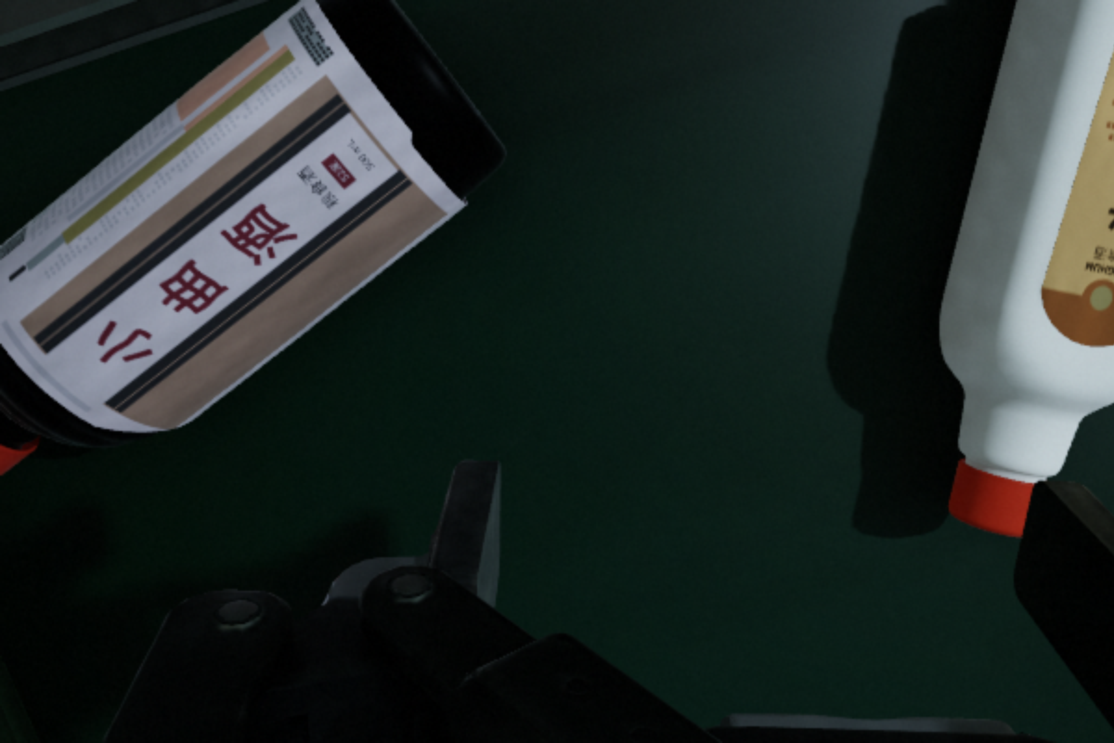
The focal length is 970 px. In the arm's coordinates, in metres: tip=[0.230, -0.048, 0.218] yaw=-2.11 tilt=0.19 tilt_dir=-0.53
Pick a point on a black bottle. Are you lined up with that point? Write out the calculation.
Black bottle: pixel (303, 158)
Spot straight below the gripper: (666, 353)
Offset right in the image ≈ -0.107 m
Offset up in the image ≈ 0.060 m
Image right, in the arm's axes = (cos(yaw), sin(yaw)) = (cos(-2.11), sin(-2.11)) = (-0.513, -0.858)
Image up, in the arm's axes = (-sin(yaw), cos(yaw)) = (0.858, -0.513)
Move = offset right × image right + offset up × image up = -0.107 × (-0.513, -0.858) + 0.060 × (0.858, -0.513) = (0.106, 0.061) m
Goal = tip + move = (0.230, -0.048) + (0.106, 0.061) = (0.336, 0.013) m
Length of the move = √(0.106² + 0.061²) = 0.122 m
Lined up (within 0.02 m)? 0.122 ≥ 0.02, so no
